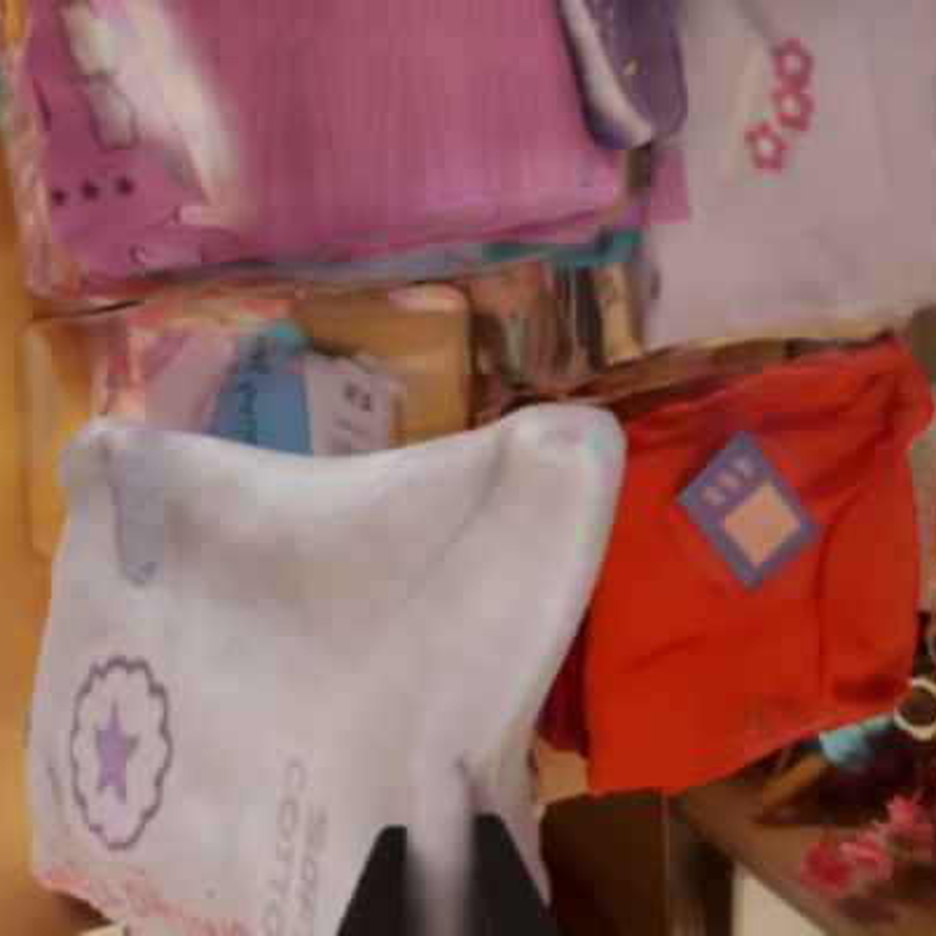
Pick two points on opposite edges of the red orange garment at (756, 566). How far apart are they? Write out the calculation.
Real size ≈ 22.0 cm
Edges: (742, 767), (771, 367)
Size in pixels = √((771 − 742)² + (767 − 367)²) = 401 px
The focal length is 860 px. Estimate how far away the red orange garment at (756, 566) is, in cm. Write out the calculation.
Depth = focal length × real size / size in pixels = 860 × 22.0 / 401 = 47.2 cm
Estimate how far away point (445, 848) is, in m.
0.10
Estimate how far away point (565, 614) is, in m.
0.12
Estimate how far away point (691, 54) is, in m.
0.33
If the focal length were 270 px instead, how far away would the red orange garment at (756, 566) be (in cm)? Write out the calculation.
Depth = focal length × real size / size in pixels = 270 × 22.0 / 401 = 14.8 cm
